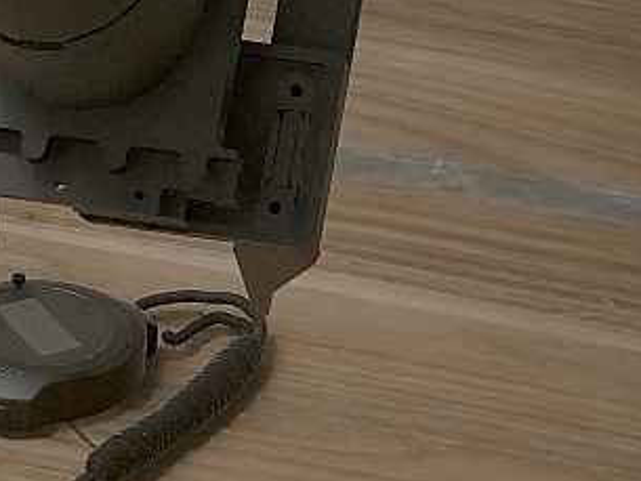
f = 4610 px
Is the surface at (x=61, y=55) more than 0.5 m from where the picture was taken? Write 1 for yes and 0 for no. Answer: 1
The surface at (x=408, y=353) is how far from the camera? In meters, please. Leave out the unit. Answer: 1.43
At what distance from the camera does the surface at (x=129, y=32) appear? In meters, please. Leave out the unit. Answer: 1.08
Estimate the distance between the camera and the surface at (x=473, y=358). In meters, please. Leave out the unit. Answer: 1.43
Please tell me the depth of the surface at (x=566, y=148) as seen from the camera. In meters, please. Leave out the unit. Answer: 1.56
